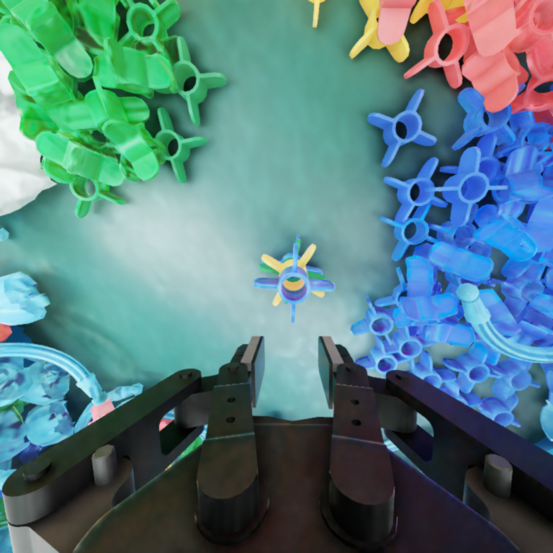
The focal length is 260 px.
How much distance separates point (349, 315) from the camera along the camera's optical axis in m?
0.258

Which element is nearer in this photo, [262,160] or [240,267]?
[262,160]

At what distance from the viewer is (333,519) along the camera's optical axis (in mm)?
49

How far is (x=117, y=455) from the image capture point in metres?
0.072

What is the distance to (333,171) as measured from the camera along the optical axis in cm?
22.0

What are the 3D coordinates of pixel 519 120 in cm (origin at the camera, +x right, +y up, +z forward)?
(18.6, 11.9, 19.5)

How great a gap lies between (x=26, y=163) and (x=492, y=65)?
0.350m

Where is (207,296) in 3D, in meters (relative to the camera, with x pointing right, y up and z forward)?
(-0.070, -0.020, 0.258)

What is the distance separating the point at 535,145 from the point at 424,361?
0.675ft

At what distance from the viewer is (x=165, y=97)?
0.208 metres

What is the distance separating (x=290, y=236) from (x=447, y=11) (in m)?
0.186

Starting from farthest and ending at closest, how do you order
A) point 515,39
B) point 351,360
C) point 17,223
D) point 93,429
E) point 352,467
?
point 17,223
point 515,39
point 351,360
point 93,429
point 352,467

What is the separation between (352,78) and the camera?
0.200m

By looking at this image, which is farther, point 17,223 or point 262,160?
point 17,223

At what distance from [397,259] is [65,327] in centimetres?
34.3

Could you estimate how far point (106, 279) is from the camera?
0.256m

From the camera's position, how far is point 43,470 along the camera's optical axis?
0.059 metres
